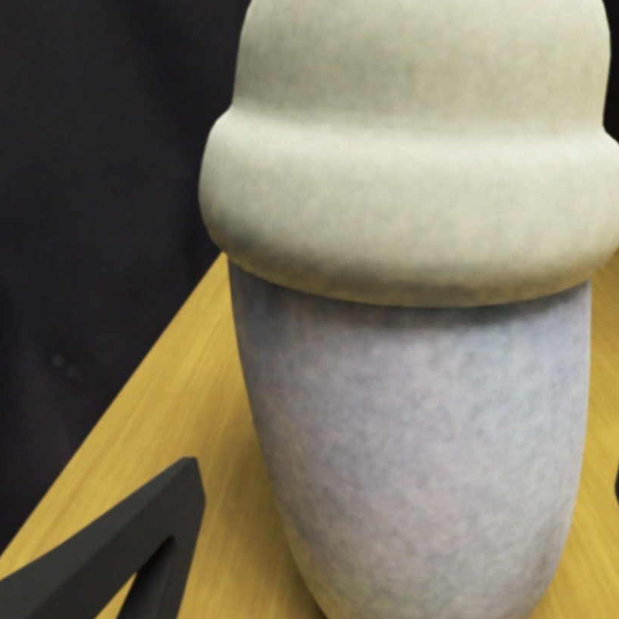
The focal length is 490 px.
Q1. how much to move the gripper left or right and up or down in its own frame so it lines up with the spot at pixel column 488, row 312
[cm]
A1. right: 1.6 cm / up: 3.5 cm

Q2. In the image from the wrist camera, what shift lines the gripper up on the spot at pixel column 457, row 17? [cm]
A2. right: 0.8 cm / up: 8.9 cm

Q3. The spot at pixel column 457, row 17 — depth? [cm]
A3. 8.8 cm

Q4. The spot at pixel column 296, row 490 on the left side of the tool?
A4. yes

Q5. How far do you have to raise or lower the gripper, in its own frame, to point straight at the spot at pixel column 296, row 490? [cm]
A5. down: 1.3 cm

